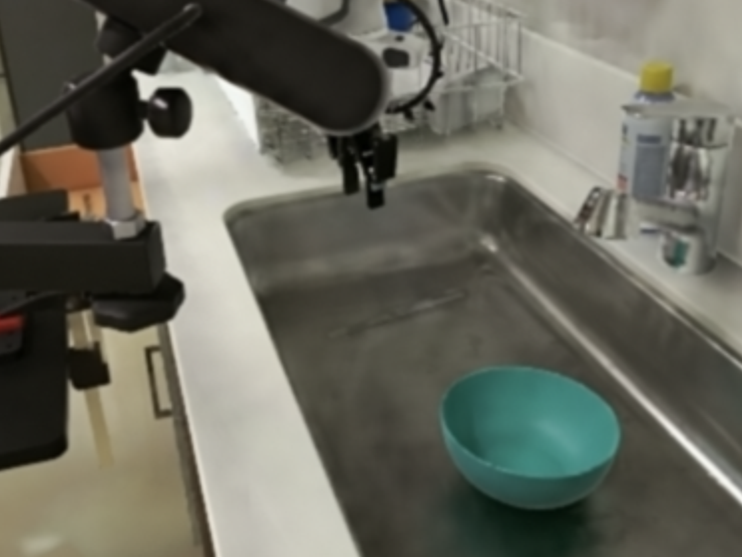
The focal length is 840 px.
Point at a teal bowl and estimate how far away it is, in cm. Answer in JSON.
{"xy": [531, 436], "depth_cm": 90.3}
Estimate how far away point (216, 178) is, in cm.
128.5
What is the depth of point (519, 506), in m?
0.798
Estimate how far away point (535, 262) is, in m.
1.163
